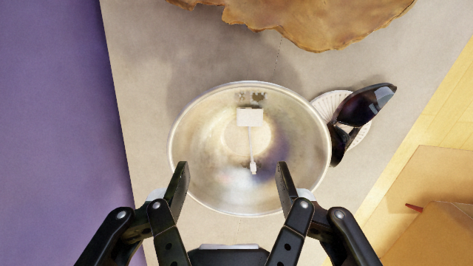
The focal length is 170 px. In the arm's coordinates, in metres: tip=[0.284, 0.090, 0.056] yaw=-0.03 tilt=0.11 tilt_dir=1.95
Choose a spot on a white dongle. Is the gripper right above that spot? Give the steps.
White dongle: pixel (247, 114)
Going straight down, the gripper lands at: (237, 118)
Gap right in the image ≈ 0.014 m
Gap up in the image ≈ 0.007 m
Image right, in the arm's axes = (cos(yaw), sin(yaw)) = (cos(-0.03), sin(-0.03)) = (1.000, -0.030)
Image up, in the arm's axes = (-sin(yaw), cos(yaw)) = (0.030, 1.000)
Move = gap right * image right + gap up * image up = 0.014 * (1.000, -0.030) + 0.007 * (0.030, 1.000) = (0.014, 0.007) m
Goal = tip + move = (0.284, 0.090) + (0.014, 0.007) = (0.298, 0.097) m
Distance to move = sqrt(0.014^2 + 0.007^2) = 0.016 m
Lined up (within 0.02 m)? 0.016 < 0.02, so yes
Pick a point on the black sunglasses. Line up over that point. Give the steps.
Black sunglasses: pixel (358, 103)
Going straight down, the gripper lands at: (237, 118)
Gap right in the image ≈ 0.154 m
Gap up in the image ≈ 0.028 m
Image right, in the arm's axes = (cos(yaw), sin(yaw)) = (cos(-0.03), sin(-0.03)) = (1.000, -0.030)
Image up, in the arm's axes = (-sin(yaw), cos(yaw)) = (0.030, 1.000)
Move = gap right * image right + gap up * image up = 0.154 * (1.000, -0.030) + 0.028 * (0.030, 1.000) = (0.155, 0.023) m
Goal = tip + move = (0.284, 0.090) + (0.155, 0.023) = (0.439, 0.113) m
Distance to move = sqrt(0.155^2 + 0.023^2) = 0.157 m
Already lined up (within 0.02 m)? 0.157 >= 0.02, so no
